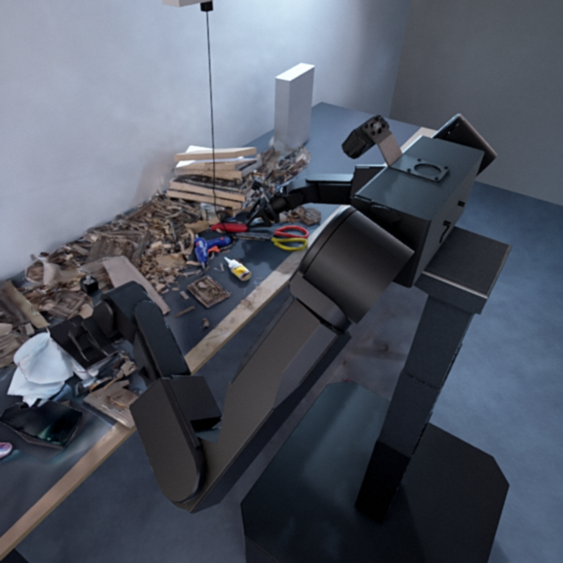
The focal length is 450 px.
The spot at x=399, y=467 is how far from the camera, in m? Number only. 1.00
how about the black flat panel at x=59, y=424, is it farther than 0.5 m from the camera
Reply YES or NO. YES.
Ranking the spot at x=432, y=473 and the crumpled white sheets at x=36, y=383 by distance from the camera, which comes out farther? spot at x=432, y=473
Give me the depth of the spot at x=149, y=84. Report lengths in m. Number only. 1.36
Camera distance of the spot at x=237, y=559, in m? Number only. 1.34
